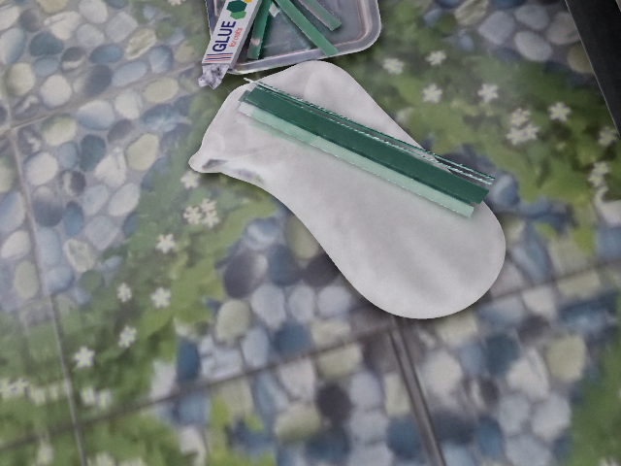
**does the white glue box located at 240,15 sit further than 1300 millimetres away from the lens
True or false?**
false

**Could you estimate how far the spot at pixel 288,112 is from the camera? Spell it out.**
six hundred fifty-six millimetres

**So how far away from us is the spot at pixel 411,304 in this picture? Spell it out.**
six hundred twenty-four millimetres

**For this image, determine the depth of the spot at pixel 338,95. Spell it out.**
six hundred sixty-six millimetres

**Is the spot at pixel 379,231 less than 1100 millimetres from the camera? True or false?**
true

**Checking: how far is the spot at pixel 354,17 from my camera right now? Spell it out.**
seven hundred twenty-three millimetres

